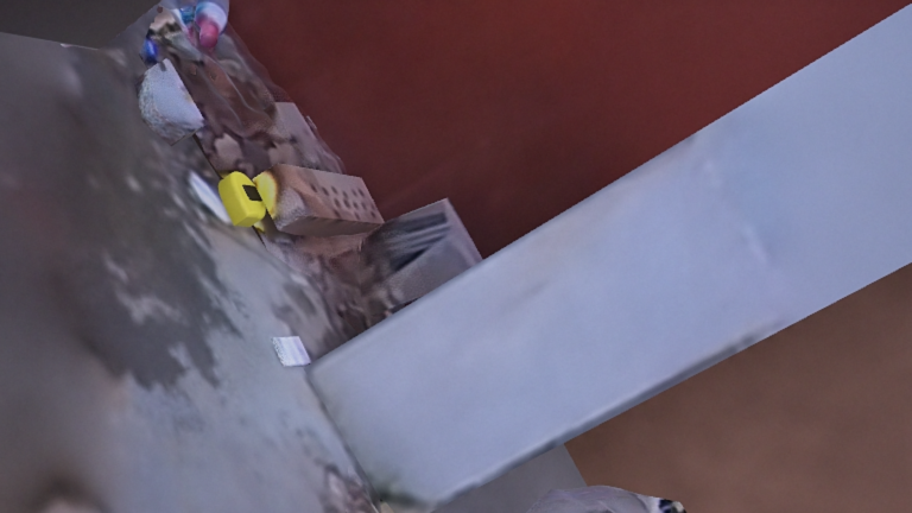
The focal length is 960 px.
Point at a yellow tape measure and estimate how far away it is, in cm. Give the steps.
Position in the image: (251, 211)
Edge pixels: (229, 174), (254, 224)
Size in pixels = sqrt((254 - 229)**2 + (224 - 174)**2) = 56 px
True size ~ 7.9 cm
Distance from the camera = focal length * true size / size in pixels = 960 * 7.9 / 56 = 135.4 cm
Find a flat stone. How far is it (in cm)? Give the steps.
Position in the image: (158, 99)
Edge pixels: (145, 71), (184, 138)
Size in pixels = sqrt((184 - 145)**2 + (138 - 71)**2) = 78 px
True size ~ 10.7 cm
Distance from the camera = focal length * true size / size in pixels = 960 * 10.7 / 78 = 131.7 cm
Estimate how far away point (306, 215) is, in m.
1.382
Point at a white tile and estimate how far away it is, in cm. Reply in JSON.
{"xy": [298, 358], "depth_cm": 130.8}
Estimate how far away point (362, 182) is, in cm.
164.5
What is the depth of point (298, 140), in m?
1.569
